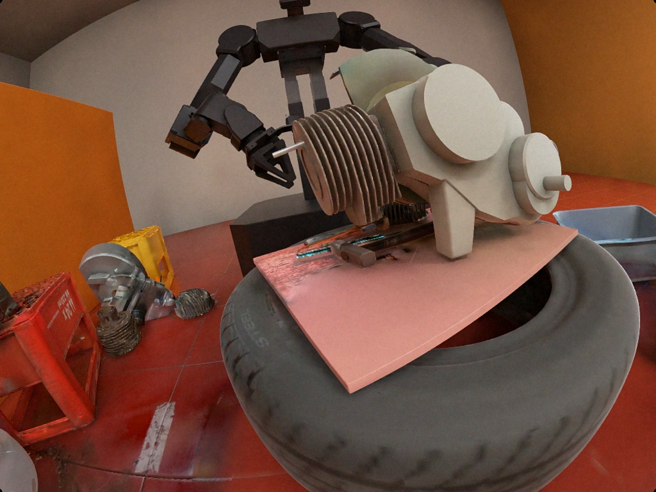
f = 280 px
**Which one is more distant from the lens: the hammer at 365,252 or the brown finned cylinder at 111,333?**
The brown finned cylinder.

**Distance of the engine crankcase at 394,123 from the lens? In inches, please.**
10.9 inches.

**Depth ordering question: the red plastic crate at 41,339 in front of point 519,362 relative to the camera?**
Nope.

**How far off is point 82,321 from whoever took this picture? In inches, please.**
23.9 inches.

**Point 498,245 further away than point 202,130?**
Nope.

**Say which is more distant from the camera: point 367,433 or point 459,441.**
Point 367,433.

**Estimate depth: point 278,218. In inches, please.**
28.5 inches.

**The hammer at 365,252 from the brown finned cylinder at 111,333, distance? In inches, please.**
27.9 inches.

